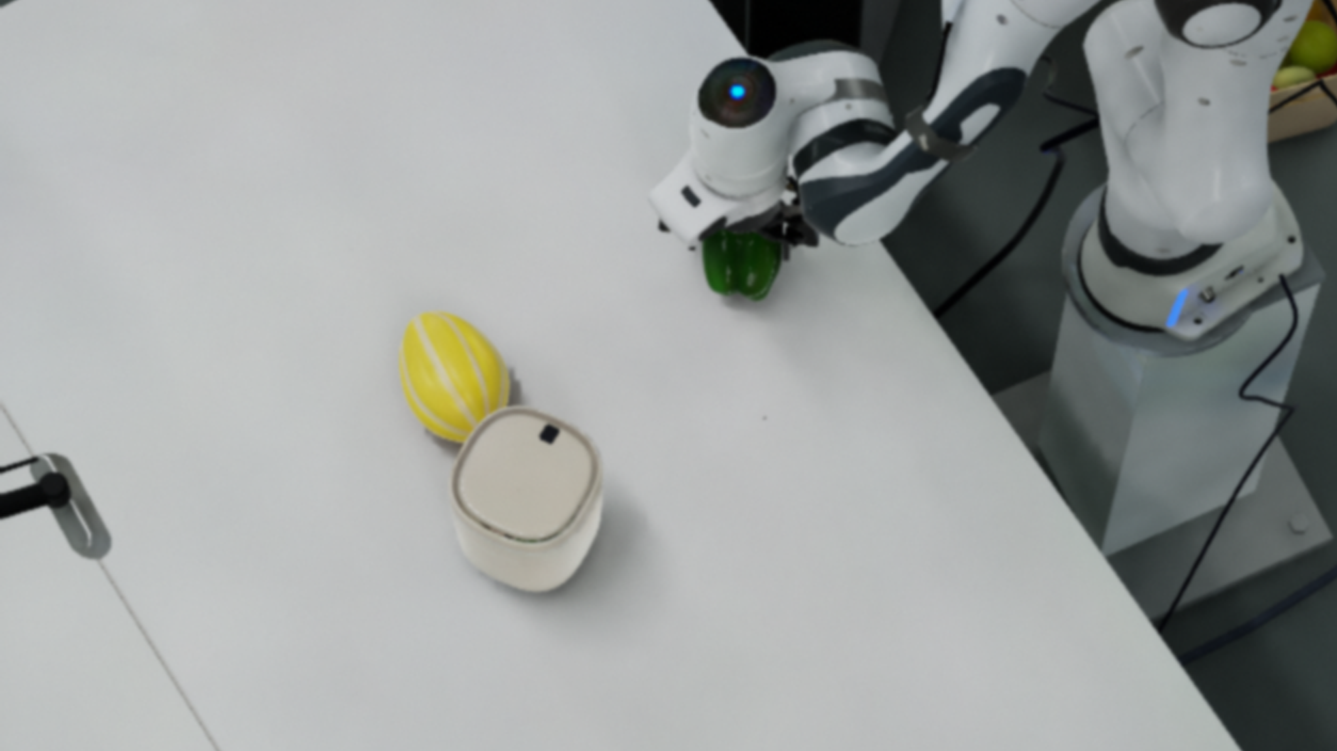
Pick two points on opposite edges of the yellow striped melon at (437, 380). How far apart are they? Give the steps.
Real span ≈ 9.8 cm
Edges: (408, 405), (487, 338)
Span in the image = √((487 − 408)² + (405 − 338)²) = 104 px
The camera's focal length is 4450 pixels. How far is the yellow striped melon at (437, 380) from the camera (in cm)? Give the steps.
Depth = focal length × real span ÷ span in the image = 4450 × 9.8 ÷ 104 = 419.3 cm
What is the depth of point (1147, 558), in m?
5.03
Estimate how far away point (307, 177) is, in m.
4.33
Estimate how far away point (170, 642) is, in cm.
414.7
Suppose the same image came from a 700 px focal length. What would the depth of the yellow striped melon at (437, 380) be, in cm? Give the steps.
Depth = focal length × real span ÷ span in the image = 700 × 9.8 ÷ 104 = 66.0 cm
